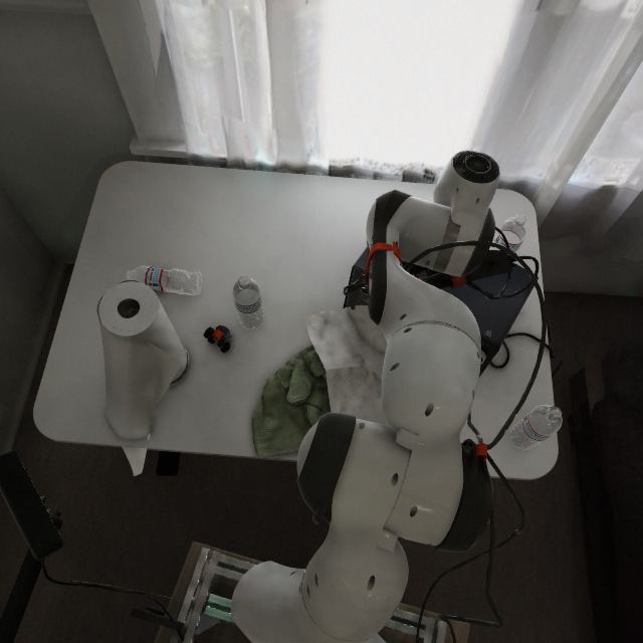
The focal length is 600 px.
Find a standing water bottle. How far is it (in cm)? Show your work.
Location: (246, 298)
Edges: (235, 306), (262, 301)
Span in pixels = √((262 − 235)² + (306 − 301)²) = 27 px
Real span ≈ 6.2 cm
Distance from the camera = focal length × real span / span in pixels = 600 × 6.2 / 27 = 137.8 cm
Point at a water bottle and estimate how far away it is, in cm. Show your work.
Location: (190, 281)
Edges: (126, 273), (201, 284)
Span in pixels = √((201 − 126)² + (284 − 273)²) = 76 px
Real span ≈ 18.7 cm
Distance from the camera = focal length × real span / span in pixels = 600 × 18.7 / 76 = 147.6 cm
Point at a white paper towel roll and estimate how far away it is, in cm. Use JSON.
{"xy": [144, 337], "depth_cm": 116.2}
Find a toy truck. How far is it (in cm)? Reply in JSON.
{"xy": [224, 332], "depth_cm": 139.8}
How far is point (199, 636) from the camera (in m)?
1.163
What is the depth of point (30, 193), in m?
1.981
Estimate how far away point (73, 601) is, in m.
1.869
